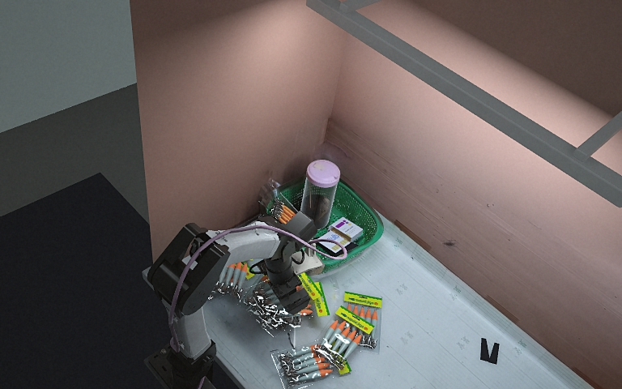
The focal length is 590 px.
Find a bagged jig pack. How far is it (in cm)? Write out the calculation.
Position in the image: (342, 351)
Opposite edges: (323, 327), (358, 351)
Size in pixels = sqrt((358 - 323)^2 + (351 - 327)^2) = 42 px
Real size: about 9.9 cm
Distance from the camera = focal length * real size / size in pixels = 590 * 9.9 / 42 = 139.1 cm
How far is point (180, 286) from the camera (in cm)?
93.7
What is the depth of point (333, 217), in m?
1.671
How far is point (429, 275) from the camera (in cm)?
158.0
